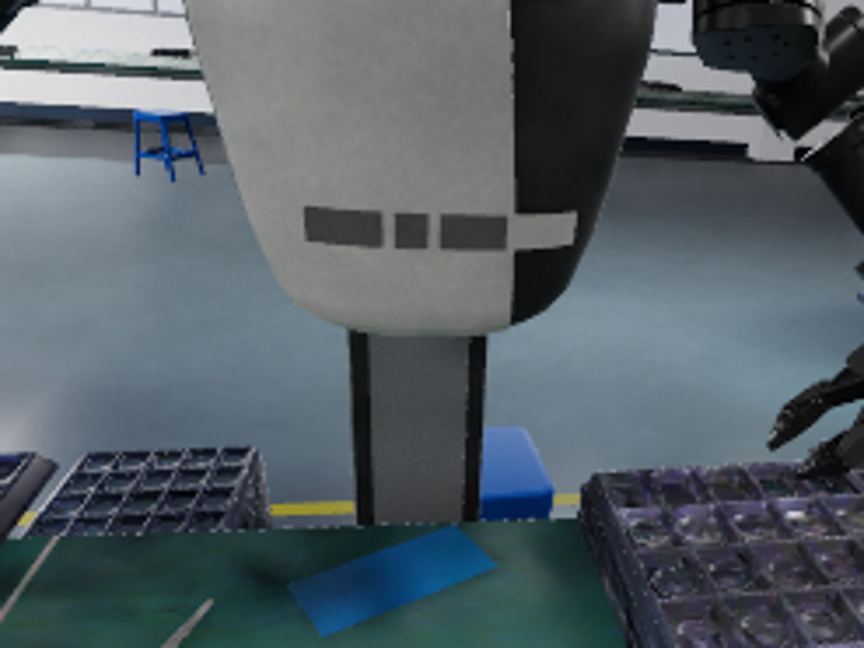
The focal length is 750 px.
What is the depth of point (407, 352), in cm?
78.1
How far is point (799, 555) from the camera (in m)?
0.74
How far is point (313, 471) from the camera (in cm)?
221.7
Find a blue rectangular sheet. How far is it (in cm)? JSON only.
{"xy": [365, 583], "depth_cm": 73.4}
